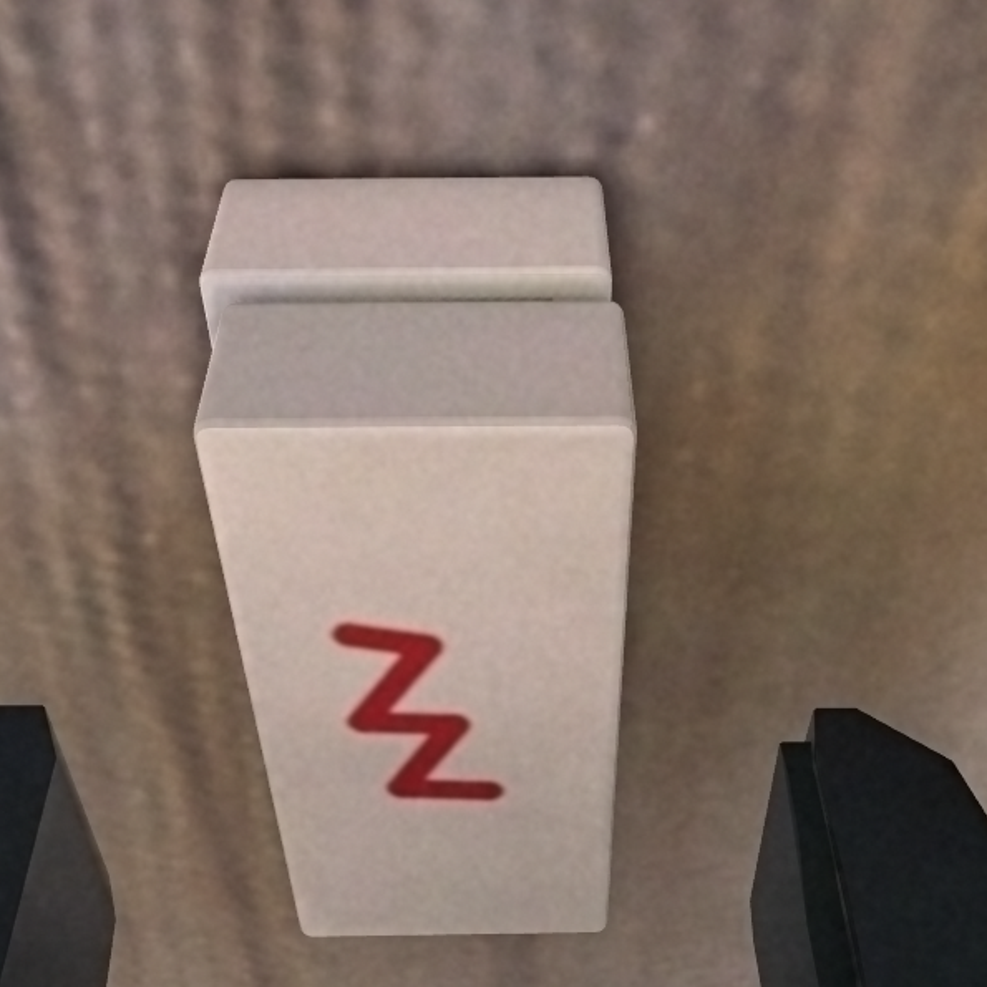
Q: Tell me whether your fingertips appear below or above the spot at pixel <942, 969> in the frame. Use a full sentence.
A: The fingertips appear above the spot at pixel <942, 969> in the frame.
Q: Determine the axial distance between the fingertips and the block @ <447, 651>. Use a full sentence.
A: In the pointing direction, the distance still to close between the jaws and the block @ <447, 651> is 0.006m.
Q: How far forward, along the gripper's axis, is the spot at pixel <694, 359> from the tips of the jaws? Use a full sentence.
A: Moving straight along its axis, the tool tip reaches the level of the spot at pixel <694, 359> after 0.037m.
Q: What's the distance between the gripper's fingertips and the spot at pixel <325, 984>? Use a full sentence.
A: The distance from the fingertips to the spot at pixel <325, 984> is 0.096m.
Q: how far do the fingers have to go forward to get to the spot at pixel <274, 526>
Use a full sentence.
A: The forward distance from the fingertips along the gripper's pointing direction to the spot at pixel <274, 526> is 0.006m.
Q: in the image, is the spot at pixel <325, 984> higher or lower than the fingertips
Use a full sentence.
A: The spot at pixel <325, 984> is lower in the image.
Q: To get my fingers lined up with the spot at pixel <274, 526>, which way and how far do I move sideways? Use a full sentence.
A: The left/right gap between the gripper fingers and the spot at pixel <274, 526> measures 0.010m left.
